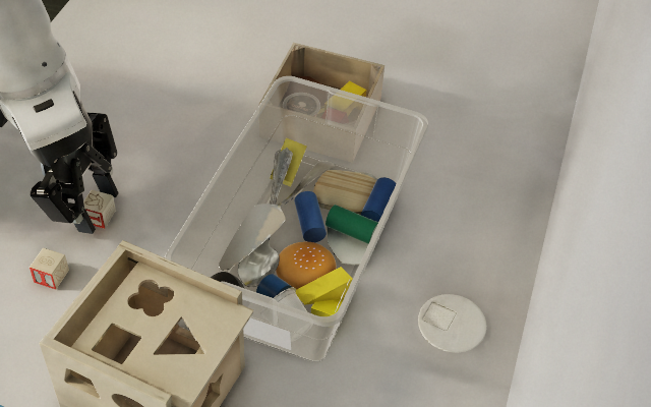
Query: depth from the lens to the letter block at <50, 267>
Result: 43.4 inches
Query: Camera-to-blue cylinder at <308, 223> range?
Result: 45.7 inches
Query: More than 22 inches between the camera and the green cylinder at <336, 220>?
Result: Yes
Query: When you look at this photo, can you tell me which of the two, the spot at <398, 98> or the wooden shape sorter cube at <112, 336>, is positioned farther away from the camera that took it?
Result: The spot at <398, 98>
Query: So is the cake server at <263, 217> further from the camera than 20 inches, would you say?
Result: Yes
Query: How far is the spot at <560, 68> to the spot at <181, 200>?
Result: 23.3 inches
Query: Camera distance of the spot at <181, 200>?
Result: 47.9 inches
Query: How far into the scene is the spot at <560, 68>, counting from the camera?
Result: 55.7 inches
